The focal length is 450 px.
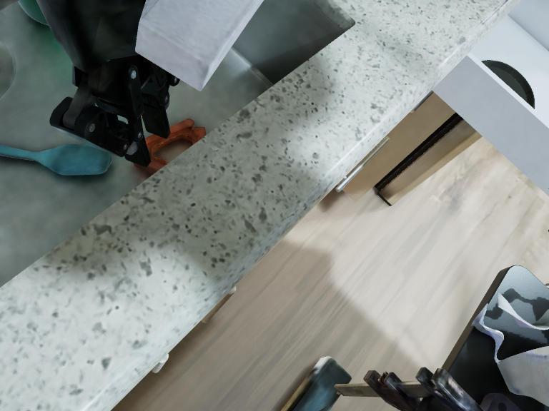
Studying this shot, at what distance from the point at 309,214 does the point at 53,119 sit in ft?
3.49

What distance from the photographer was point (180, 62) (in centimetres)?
21.0

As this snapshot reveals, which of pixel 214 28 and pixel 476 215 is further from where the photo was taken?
pixel 476 215

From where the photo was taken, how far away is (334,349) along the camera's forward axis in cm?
118.1

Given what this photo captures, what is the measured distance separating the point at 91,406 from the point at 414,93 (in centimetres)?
35.3

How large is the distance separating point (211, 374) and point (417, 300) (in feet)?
2.05

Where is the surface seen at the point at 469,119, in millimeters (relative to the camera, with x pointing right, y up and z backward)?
(264, 117, -610)

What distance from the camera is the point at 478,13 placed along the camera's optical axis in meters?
0.48

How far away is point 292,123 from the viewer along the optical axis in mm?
358

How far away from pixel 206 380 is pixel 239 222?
2.843 feet

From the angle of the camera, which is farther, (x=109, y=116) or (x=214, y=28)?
(x=109, y=116)

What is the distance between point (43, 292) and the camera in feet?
0.86

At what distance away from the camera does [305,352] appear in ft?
3.80

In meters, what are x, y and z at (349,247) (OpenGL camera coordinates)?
(0.218, -0.124, -1.311)

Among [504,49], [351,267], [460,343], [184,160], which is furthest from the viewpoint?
[351,267]

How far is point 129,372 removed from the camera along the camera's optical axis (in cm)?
26.0

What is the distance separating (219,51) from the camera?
0.21m
